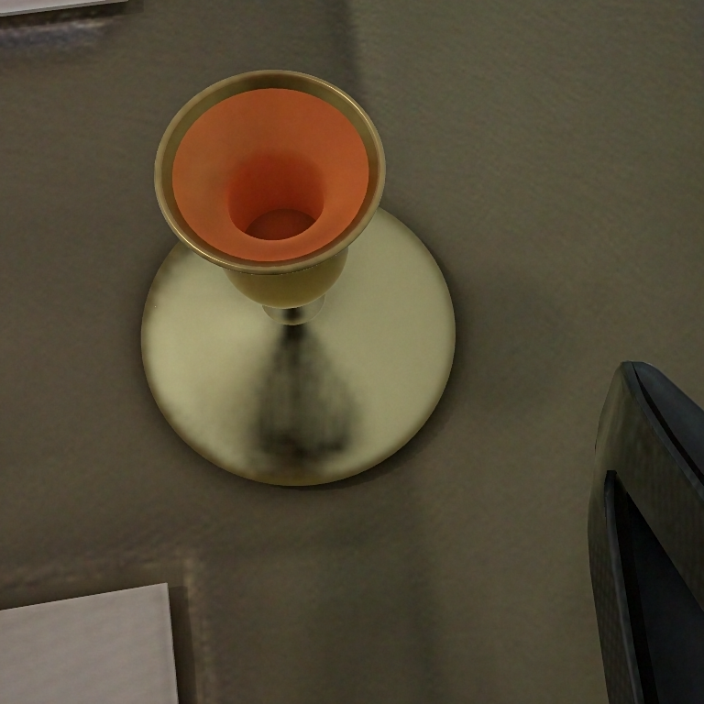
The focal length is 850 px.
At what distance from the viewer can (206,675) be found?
0.174m

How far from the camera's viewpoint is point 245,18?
22.6 centimetres

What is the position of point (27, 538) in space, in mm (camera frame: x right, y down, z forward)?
(-70, 40, 183)

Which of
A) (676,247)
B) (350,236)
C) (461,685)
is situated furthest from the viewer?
(676,247)

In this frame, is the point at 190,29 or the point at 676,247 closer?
the point at 676,247

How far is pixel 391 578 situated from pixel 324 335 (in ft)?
0.176

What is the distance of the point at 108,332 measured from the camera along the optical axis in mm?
198

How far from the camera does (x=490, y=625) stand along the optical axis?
0.177 metres

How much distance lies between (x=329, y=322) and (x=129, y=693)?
8.4cm

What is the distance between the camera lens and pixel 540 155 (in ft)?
0.698

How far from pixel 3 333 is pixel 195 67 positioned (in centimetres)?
8.4

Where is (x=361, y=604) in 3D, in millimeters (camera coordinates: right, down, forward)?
(2, 53, 178)

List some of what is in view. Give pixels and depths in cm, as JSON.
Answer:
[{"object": "brass candle holder", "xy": [353, 358], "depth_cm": 17.7}]

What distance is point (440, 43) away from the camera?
8.80 inches

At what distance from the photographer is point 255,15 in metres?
0.227

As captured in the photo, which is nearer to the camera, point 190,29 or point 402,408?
point 402,408

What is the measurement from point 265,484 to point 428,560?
0.128 ft

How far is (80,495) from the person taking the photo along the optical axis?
7.31 inches
